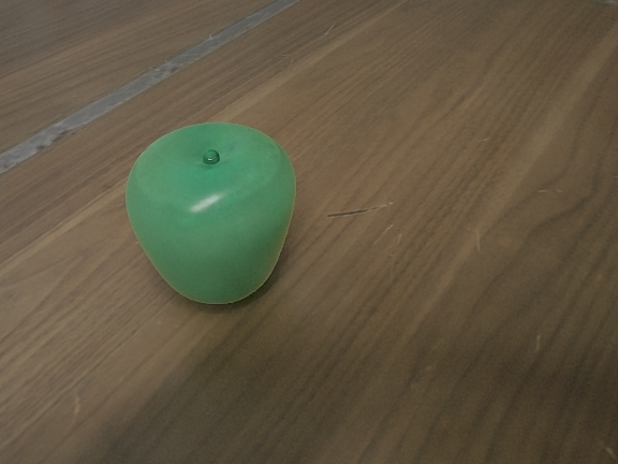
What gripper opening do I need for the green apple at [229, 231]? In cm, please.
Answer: about 6.6 cm
